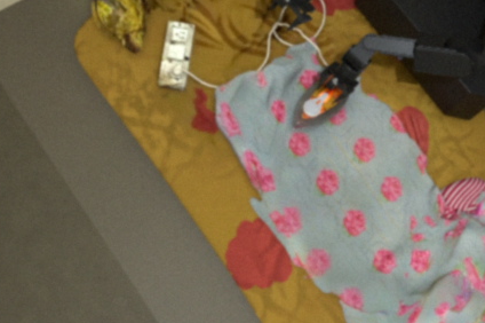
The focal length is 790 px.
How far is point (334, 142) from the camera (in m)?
2.492
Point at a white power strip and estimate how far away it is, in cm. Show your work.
Position in the image: (179, 48)
Opposite edges: (170, 89), (181, 23)
Size in the image = √((181 - 170)² + (89 - 23)²) = 67 px
True size ≈ 22.1 cm
Depth = focal length × true size / size in the image = 790 × 22.1 / 67 = 260.6 cm
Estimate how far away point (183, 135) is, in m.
2.414
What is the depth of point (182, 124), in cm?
242.8
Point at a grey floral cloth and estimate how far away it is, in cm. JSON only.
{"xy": [367, 241], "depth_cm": 238.2}
